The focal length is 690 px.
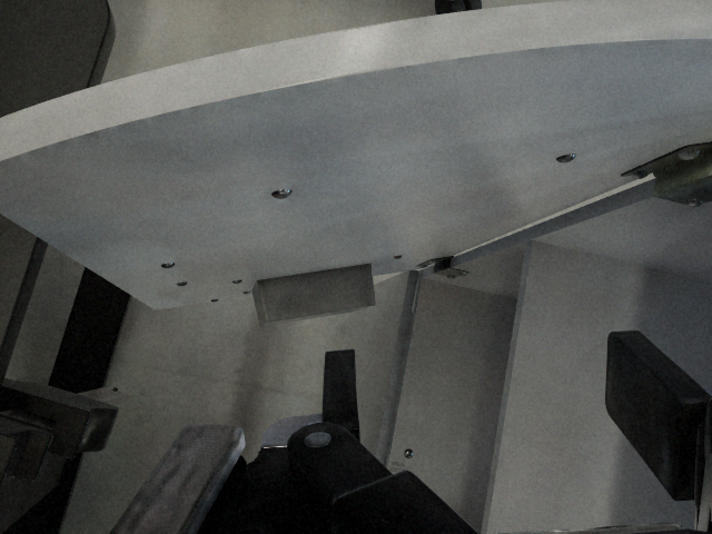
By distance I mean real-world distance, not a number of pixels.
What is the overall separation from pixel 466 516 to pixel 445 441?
72 mm

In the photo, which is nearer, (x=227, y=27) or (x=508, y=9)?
(x=508, y=9)

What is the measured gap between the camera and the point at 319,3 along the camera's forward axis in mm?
1055

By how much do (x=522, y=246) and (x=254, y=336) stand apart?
1.971 ft

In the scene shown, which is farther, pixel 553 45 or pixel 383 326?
pixel 383 326

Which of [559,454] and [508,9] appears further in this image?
[559,454]

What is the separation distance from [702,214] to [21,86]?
0.295 meters

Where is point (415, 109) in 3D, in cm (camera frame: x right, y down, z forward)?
(1.3, -3.5, 15.4)

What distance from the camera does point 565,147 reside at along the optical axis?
0.725 ft

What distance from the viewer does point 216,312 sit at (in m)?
0.972

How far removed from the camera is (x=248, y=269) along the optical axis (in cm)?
41.5

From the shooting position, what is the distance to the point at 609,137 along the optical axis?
0.217 meters

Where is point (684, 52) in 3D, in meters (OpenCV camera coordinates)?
(0.070, -0.046, 0.146)

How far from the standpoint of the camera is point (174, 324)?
3.146 ft

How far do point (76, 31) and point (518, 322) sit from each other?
0.284 m

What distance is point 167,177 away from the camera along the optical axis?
175 millimetres

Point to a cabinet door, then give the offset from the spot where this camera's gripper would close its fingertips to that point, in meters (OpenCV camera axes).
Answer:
(350, 187), offset (-0.032, -0.050, 0.056)

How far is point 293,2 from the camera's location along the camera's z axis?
1047mm
